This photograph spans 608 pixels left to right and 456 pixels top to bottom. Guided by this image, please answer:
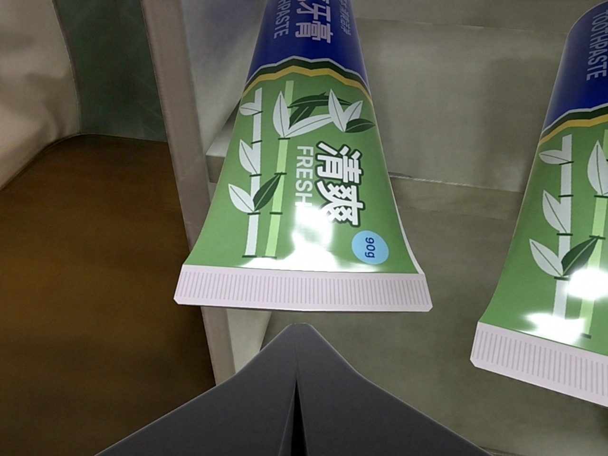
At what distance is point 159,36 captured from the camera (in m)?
0.139

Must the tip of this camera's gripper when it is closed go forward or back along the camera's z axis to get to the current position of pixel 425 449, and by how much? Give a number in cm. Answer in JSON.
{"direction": "back", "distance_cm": 5.6}

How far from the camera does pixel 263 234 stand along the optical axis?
118mm

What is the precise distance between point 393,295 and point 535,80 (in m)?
0.145

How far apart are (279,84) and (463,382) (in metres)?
0.204

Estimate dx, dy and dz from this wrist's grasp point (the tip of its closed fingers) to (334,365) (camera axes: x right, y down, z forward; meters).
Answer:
(0.004, -0.007, -0.032)

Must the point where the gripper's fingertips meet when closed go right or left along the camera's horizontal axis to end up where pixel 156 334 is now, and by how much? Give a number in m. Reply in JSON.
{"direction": "left", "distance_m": 0.092}

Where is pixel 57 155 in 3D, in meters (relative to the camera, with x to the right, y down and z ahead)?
(-0.228, -0.067, 0.469)

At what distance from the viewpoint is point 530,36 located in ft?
0.803

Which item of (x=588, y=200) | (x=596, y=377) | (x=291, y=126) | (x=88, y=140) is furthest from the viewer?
(x=88, y=140)

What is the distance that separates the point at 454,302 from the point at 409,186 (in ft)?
0.605

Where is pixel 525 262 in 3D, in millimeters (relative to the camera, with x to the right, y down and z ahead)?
(49, 8, 112)

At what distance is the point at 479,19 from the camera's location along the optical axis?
14.13 inches

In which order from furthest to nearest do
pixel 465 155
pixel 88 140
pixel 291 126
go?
pixel 88 140, pixel 465 155, pixel 291 126

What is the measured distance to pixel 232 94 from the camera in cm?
18.4

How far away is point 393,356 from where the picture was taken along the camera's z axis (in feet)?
0.951

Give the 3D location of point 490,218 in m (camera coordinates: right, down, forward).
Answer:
(0.141, -0.007, 0.384)

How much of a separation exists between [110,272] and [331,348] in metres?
0.319

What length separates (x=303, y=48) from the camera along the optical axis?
0.518 feet

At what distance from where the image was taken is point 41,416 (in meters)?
0.276

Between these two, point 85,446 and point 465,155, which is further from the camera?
point 85,446

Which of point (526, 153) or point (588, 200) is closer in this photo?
point (588, 200)

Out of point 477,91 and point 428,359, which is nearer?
point 477,91

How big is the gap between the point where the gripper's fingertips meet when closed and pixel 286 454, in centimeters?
4.9

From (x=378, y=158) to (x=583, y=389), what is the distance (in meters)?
0.074

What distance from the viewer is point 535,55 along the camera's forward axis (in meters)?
0.228

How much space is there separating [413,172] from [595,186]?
52mm
